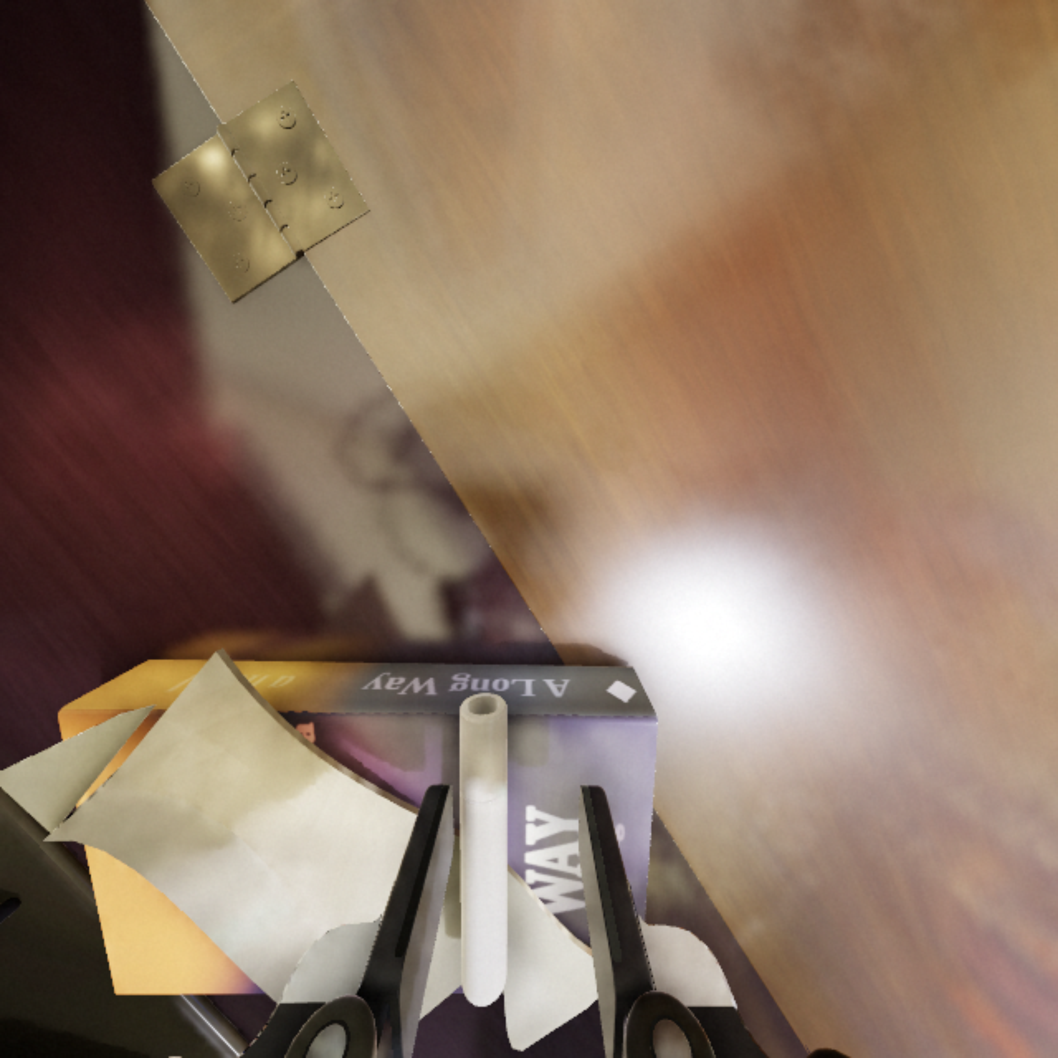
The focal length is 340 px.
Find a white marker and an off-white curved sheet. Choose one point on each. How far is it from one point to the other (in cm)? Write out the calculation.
White marker: at (483, 923), depth ≈ 9.5 cm
Off-white curved sheet: at (194, 802), depth ≈ 7.8 cm
Offset in the image plane ≈ 8.1 cm
Depth offset = 9.5 - 7.8 = 1.7 cm
Total distance = √(offset in the image plane² + depth offset²) = √(8.1² + 1.7²) = 8.3 cm
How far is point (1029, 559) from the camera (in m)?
0.139
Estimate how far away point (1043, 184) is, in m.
0.121
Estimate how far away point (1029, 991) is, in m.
0.167
